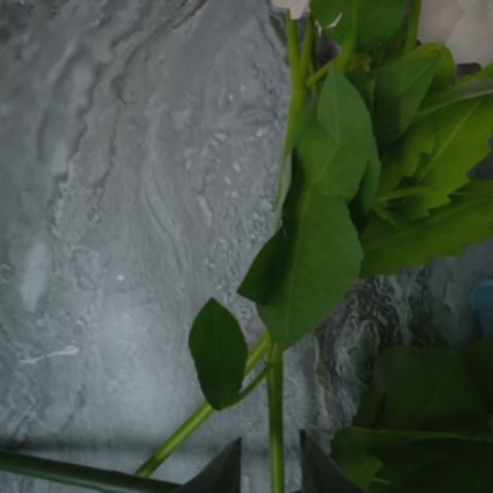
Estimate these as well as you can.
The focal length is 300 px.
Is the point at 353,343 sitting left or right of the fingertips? right
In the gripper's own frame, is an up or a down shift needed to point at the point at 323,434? down
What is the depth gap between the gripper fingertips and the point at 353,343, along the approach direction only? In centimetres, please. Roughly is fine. 4
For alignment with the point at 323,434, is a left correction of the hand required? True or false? False.
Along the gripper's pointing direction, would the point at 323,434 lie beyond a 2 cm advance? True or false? True.
